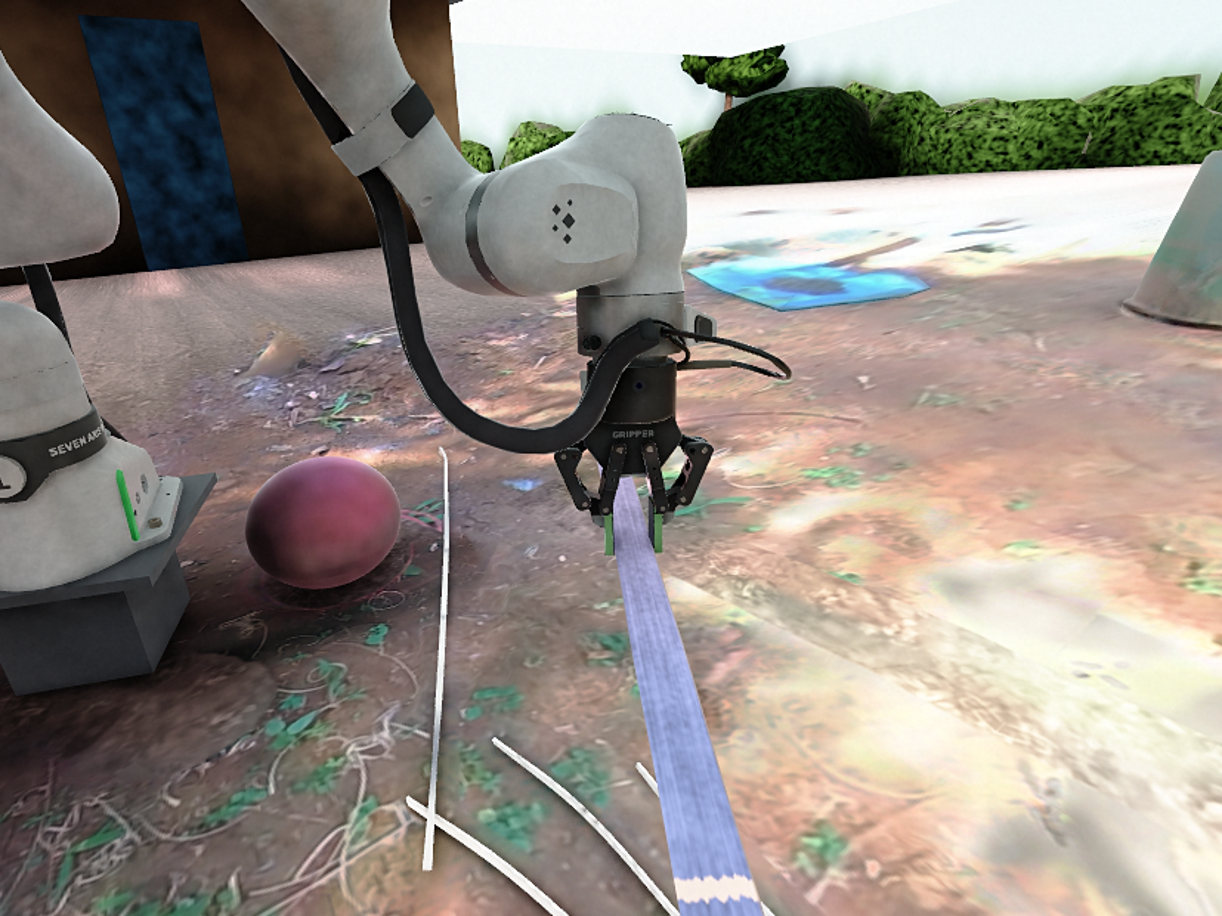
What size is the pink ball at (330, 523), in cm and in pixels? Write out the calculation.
Actual span ≈ 18.7 cm
Endpoints: (245, 523), (400, 523)
Span in the image = 400 - 245 = 155 px
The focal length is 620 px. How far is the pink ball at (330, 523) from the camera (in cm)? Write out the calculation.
Distance from the camera = focal length * actual span / span in the image = 620 * 18.7 / 155 = 74.8 cm
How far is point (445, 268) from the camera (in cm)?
51.3
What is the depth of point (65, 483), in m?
0.575
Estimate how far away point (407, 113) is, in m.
0.462
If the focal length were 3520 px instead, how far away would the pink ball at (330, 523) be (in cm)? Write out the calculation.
Distance from the camera = focal length * actual span / span in the image = 3520 * 18.7 / 155 = 424.7 cm
